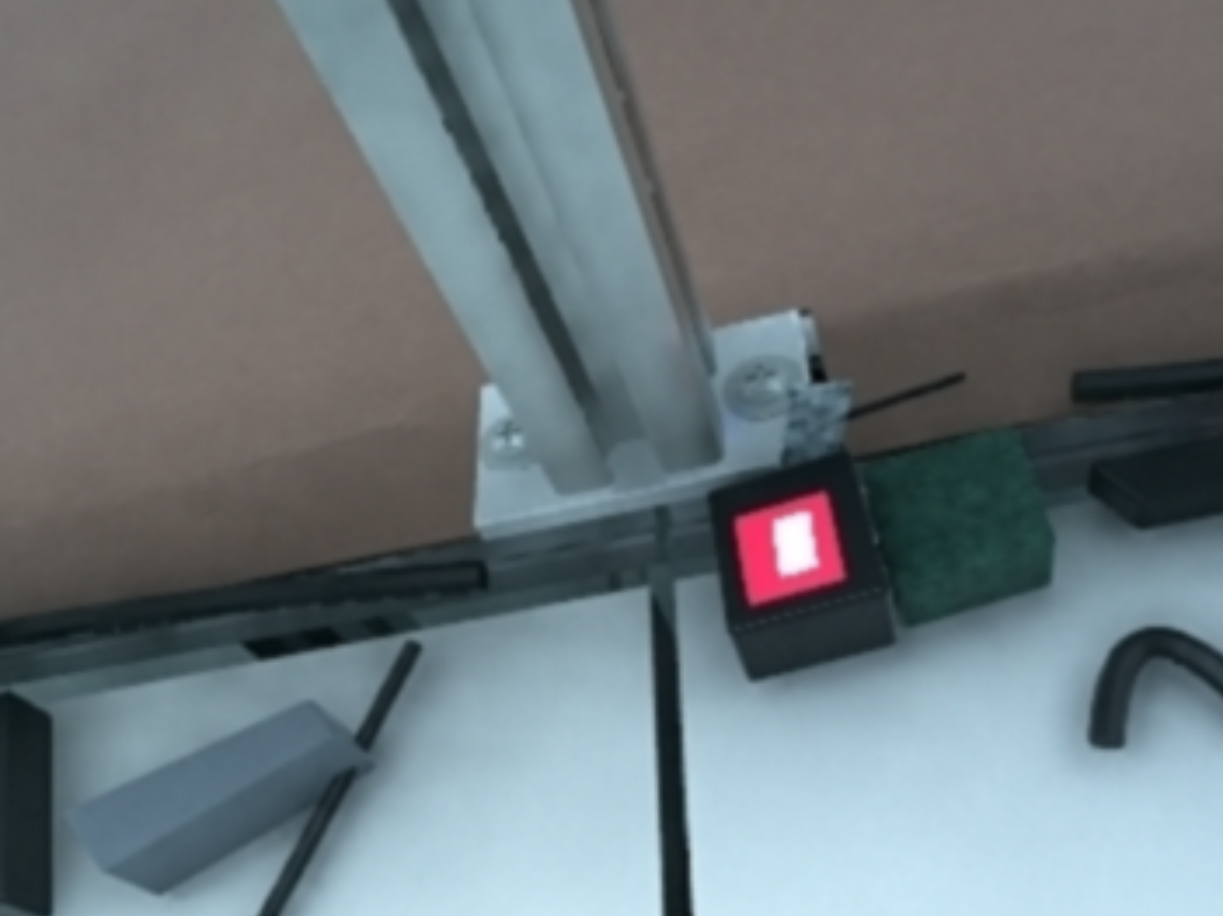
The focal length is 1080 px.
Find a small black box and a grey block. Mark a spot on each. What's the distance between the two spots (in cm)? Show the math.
Small black box: pixel (831, 583), depth ≈ 20.4 cm
Grey block: pixel (123, 830), depth ≈ 23.5 cm
Difference in the image plane ≈ 15.6 cm
Depth difference = 23.5 - 20.4 = 3.1 cm
Total distance = √(difference in the image plane² + depth difference²) = √(15.6² + 3.1²) = 15.9 cm
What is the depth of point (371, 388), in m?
0.294
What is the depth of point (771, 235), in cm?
27.2
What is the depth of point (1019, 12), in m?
0.282
